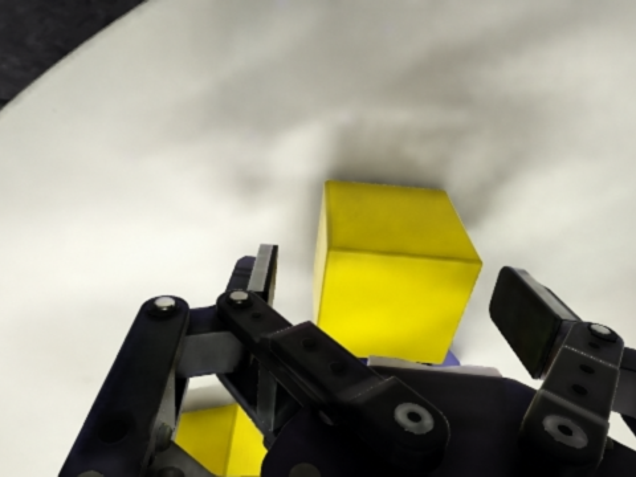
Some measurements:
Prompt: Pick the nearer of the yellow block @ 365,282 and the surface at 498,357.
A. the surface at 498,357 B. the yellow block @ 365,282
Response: B

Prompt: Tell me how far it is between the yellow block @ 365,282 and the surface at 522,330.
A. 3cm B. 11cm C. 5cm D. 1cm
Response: C

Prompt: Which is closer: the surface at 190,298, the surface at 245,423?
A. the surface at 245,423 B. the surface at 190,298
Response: B

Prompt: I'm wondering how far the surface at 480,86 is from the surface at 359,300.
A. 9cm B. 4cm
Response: A

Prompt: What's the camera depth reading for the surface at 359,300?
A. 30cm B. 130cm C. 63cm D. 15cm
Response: D

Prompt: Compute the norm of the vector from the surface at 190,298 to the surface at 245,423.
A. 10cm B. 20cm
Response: A

